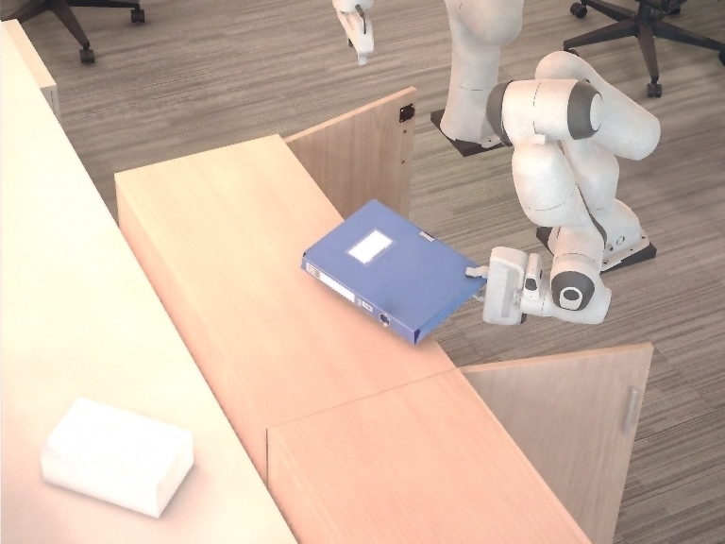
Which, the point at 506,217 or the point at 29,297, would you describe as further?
the point at 506,217

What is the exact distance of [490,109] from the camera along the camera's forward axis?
2712 mm

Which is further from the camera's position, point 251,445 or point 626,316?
point 626,316

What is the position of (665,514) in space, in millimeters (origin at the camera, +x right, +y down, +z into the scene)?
(790, 630, 3819)

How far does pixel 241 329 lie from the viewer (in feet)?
9.818

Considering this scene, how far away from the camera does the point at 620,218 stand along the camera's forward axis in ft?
10.314

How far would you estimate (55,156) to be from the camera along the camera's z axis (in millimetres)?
3688

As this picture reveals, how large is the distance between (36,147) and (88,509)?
1226 mm

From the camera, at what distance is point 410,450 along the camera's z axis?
108.17 inches

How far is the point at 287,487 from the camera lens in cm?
276.1

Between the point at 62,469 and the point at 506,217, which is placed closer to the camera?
the point at 62,469

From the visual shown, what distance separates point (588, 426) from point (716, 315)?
1.441 meters

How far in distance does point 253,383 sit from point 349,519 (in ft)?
1.279

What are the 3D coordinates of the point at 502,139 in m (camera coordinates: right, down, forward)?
(0.260, -0.246, 2.718)

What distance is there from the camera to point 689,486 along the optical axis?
12.780 feet

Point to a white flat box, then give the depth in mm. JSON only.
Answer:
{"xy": [106, 465], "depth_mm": 2774}

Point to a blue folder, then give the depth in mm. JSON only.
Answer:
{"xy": [392, 250], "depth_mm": 3073}

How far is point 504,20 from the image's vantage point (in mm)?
3237

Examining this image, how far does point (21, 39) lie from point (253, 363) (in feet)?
6.263
